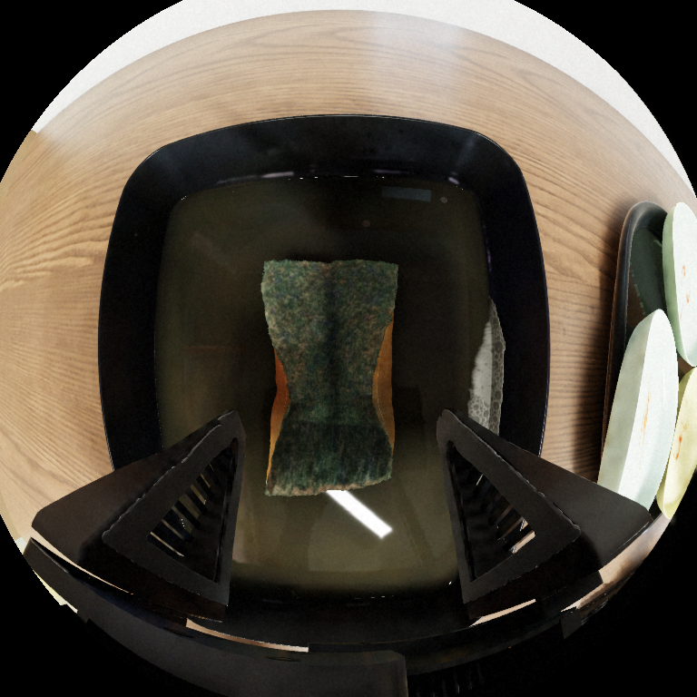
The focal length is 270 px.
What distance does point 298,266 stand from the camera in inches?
3.64

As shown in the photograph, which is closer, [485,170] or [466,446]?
[466,446]

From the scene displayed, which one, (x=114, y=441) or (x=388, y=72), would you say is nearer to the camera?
(x=114, y=441)

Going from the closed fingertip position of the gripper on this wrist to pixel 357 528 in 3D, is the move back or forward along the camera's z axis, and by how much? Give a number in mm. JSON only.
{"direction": "forward", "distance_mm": 20}

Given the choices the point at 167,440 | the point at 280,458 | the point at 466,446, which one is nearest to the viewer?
the point at 466,446

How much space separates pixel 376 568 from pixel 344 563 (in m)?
0.019

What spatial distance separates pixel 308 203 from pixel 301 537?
171 millimetres

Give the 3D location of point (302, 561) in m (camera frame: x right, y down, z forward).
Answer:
(-0.026, 0.120, 0.115)

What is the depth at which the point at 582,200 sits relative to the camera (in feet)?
0.414

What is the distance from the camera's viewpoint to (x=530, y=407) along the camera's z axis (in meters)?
0.089

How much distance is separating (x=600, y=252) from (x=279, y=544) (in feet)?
0.950

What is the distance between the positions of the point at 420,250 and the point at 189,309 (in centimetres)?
11.6

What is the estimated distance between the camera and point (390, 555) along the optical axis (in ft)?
0.380

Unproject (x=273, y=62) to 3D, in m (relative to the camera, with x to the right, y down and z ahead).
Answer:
(-0.063, -0.240, 0.123)

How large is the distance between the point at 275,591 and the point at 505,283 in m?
0.218

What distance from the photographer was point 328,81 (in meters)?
0.123

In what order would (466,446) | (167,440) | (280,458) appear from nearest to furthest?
1. (466,446)
2. (280,458)
3. (167,440)

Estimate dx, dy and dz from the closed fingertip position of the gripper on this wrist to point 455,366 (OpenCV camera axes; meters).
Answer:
(0.052, -0.019, 0.021)

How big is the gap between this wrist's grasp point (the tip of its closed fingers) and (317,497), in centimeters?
5.1

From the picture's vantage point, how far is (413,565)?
0.116 m

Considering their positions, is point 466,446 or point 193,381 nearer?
point 466,446

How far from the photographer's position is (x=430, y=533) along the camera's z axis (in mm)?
116

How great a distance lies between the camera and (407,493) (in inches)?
4.56

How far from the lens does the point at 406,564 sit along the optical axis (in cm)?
11.6

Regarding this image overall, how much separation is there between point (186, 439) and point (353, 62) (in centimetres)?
26.7

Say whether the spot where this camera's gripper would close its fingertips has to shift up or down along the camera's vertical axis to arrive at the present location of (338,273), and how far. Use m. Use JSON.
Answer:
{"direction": "up", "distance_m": 0.055}

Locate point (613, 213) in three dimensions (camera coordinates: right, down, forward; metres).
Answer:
(0.233, -0.119, 0.127)
